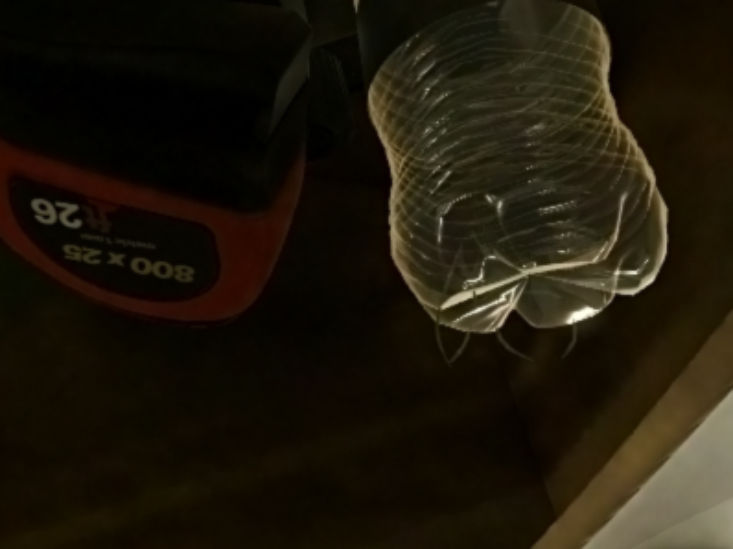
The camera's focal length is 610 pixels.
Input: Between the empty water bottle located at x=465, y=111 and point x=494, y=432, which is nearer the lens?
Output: The empty water bottle located at x=465, y=111.
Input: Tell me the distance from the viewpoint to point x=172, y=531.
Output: 16.7 centimeters.
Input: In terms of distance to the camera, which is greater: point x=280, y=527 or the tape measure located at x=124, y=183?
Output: Point x=280, y=527.
